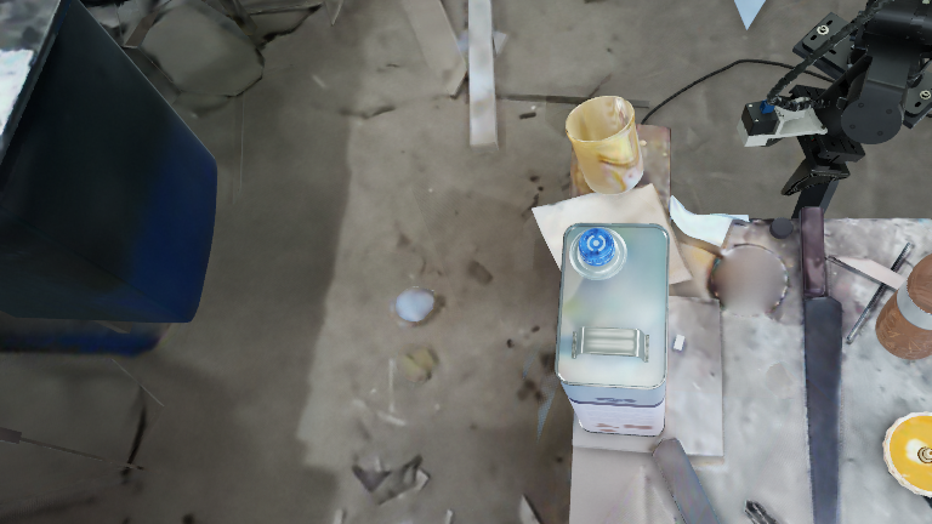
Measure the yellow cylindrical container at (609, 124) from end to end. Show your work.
Actual span ≈ 14.2 cm
Edges: (595, 97), (612, 195)
Apparent span = √((612 - 595)² + (195 - 97)²) = 99 px
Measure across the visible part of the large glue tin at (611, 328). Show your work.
Actual span ≈ 11.4 cm
Edges: (557, 327), (668, 330)
Apparent span = √((668 - 557)² + (330 - 327)²) = 111 px
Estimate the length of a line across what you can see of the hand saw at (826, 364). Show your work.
Actual span ≈ 4.5 cm
Edges: (805, 366), (841, 364)
Apparent span = √((841 - 805)² + (366 - 364)²) = 36 px
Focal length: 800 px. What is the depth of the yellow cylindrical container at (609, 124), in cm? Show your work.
Distance = focal length · actual span / apparent span = 800 · 14.2 / 99 = 114.7 cm
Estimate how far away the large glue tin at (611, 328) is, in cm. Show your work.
Distance = focal length · actual span / apparent span = 800 · 11.4 / 111 = 82.2 cm
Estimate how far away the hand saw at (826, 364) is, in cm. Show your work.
Distance = focal length · actual span / apparent span = 800 · 4.5 / 36 = 100.0 cm
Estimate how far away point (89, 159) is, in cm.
187.6
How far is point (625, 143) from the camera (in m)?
1.091
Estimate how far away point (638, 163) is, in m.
1.135
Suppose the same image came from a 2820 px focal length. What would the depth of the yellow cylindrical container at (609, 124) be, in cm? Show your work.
Distance = focal length · actual span / apparent span = 2820 · 14.2 / 99 = 404.5 cm
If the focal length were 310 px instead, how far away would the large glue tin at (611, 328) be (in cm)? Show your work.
Distance = focal length · actual span / apparent span = 310 · 11.4 / 111 = 31.8 cm
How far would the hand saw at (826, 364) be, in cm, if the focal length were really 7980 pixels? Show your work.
Distance = focal length · actual span / apparent span = 7980 · 4.5 / 36 = 997.5 cm
